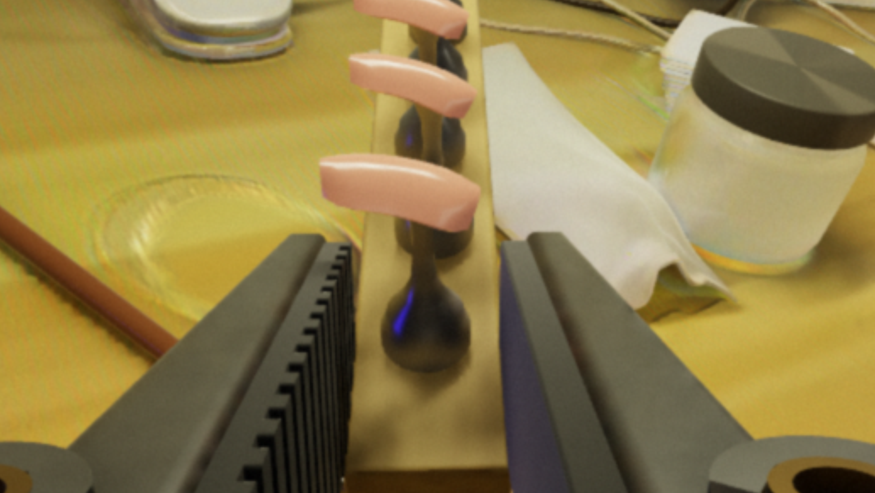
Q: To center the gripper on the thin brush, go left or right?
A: left
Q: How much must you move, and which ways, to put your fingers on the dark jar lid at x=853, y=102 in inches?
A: right by 4 in, up by 1 in, forward by 5 in
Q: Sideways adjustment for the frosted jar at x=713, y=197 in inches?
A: right by 3 in
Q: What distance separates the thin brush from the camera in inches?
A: 8 in
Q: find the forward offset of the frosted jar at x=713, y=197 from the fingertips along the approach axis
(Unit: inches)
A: 6 in
